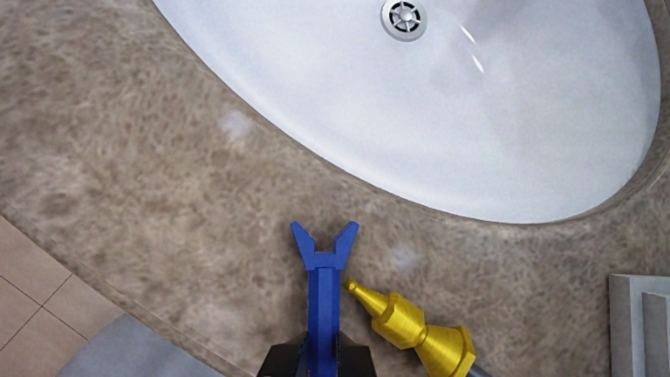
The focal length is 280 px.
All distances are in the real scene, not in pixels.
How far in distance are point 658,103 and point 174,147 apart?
0.36 metres

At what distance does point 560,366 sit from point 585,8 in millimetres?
324

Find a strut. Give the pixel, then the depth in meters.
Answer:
(327, 306), 0.137 meters

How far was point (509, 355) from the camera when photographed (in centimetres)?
16.9

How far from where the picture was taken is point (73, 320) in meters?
0.83

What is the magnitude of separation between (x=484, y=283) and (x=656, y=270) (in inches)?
5.01

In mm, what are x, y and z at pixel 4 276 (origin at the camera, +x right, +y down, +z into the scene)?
(-963, 256, 814)

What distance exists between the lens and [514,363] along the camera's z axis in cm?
16.8

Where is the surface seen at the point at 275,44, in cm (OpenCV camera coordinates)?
(-6.6, -15.8, 30.6)

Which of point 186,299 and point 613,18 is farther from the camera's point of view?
point 613,18

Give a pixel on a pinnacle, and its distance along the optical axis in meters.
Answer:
(435, 342), 0.140 meters

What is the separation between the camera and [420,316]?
14.3cm

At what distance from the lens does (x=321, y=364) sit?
134mm

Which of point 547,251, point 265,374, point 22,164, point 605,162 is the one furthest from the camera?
point 605,162

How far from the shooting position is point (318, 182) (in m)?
0.16

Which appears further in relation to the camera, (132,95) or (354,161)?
(354,161)

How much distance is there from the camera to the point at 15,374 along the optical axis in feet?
2.61

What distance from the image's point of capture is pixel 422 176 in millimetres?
284

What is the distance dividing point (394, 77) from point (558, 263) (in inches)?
10.19
